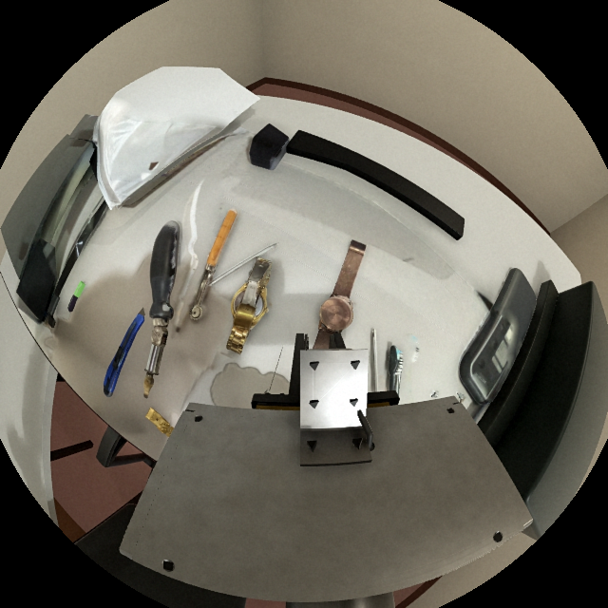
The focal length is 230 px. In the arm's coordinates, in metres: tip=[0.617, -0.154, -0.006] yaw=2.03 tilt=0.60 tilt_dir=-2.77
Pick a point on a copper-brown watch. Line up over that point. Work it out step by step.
Copper-brown watch: pixel (332, 319)
Going straight down, the gripper lands at: (312, 350)
Error right in the image ~ 0.023 m
Error up in the image ~ 0.033 m
Image right, in the arm's axes = (cos(yaw), sin(yaw)) = (cos(2.03), sin(2.03)) = (-0.443, 0.896)
Image up, in the arm's axes = (-sin(yaw), cos(yaw)) = (-0.896, -0.443)
Move = error right * image right + error up * image up = 0.023 * (-0.443, 0.896) + 0.033 * (-0.896, -0.443) = (-0.040, 0.006) m
Target = tip + move = (0.617, -0.154) + (-0.040, 0.006) = (0.577, -0.148) m
Length of the move = sqrt((-0.040)**2 + 0.006**2) = 0.040 m
Already lined up (within 0.02 m)? 0.040 >= 0.02, so no
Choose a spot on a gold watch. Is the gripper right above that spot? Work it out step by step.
Gold watch: pixel (244, 317)
Going straight down, the gripper lands at: (312, 350)
Error right in the image ~ -0.074 m
Error up in the image ~ 0.035 m
Image right, in the arm's axes = (cos(yaw), sin(yaw)) = (cos(2.03), sin(2.03)) = (-0.443, 0.896)
Image up, in the arm's axes = (-sin(yaw), cos(yaw)) = (-0.896, -0.443)
Move = error right * image right + error up * image up = -0.074 * (-0.443, 0.896) + 0.035 * (-0.896, -0.443) = (0.001, -0.082) m
Target = tip + move = (0.617, -0.154) + (0.001, -0.082) = (0.618, -0.236) m
Length of the move = sqrt(0.001**2 + (-0.082)**2) = 0.082 m
Lined up (within 0.02 m)? 0.082 >= 0.02, so no
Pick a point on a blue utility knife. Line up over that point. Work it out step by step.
Blue utility knife: pixel (120, 361)
Going straight down, the gripper lands at: (312, 350)
Error right in the image ~ -0.244 m
Error up in the image ~ -0.028 m
Image right, in the arm's axes = (cos(yaw), sin(yaw)) = (cos(2.03), sin(2.03)) = (-0.443, 0.896)
Image up, in the arm's axes = (-sin(yaw), cos(yaw)) = (-0.896, -0.443)
Move = error right * image right + error up * image up = -0.244 * (-0.443, 0.896) + (-0.028) * (-0.896, -0.443) = (0.133, -0.206) m
Target = tip + move = (0.617, -0.154) + (0.133, -0.206) = (0.750, -0.360) m
Length of the move = sqrt(0.133**2 + (-0.206)**2) = 0.245 m
Already lined up (within 0.02 m)? 0.245 >= 0.02, so no
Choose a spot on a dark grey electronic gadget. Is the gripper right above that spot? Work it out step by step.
Dark grey electronic gadget: pixel (501, 332)
Going straight down, the gripper lands at: (312, 350)
Error right in the image ~ 0.283 m
Error up in the image ~ 0.010 m
Image right, in the arm's axes = (cos(yaw), sin(yaw)) = (cos(2.03), sin(2.03)) = (-0.443, 0.896)
Image up, in the arm's axes = (-sin(yaw), cos(yaw)) = (-0.896, -0.443)
Move = error right * image right + error up * image up = 0.283 * (-0.443, 0.896) + 0.010 * (-0.896, -0.443) = (-0.134, 0.249) m
Target = tip + move = (0.617, -0.154) + (-0.134, 0.249) = (0.483, 0.095) m
Length of the move = sqrt((-0.134)**2 + 0.249**2) = 0.283 m
Lined up (within 0.02 m)? 0.283 >= 0.02, so no
